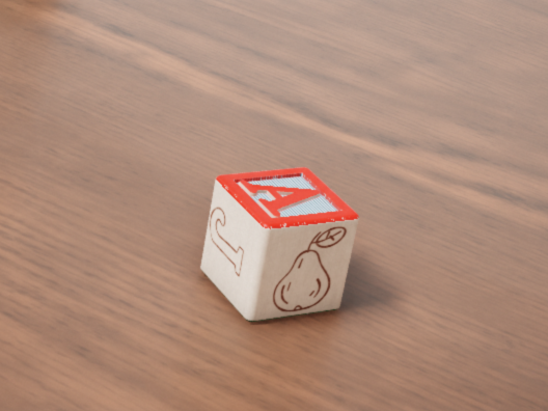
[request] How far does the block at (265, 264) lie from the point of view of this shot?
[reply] Maybe 463 mm.
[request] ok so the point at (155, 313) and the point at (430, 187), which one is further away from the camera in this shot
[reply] The point at (430, 187) sits farther back.
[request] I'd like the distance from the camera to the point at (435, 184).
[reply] The depth is 569 mm.
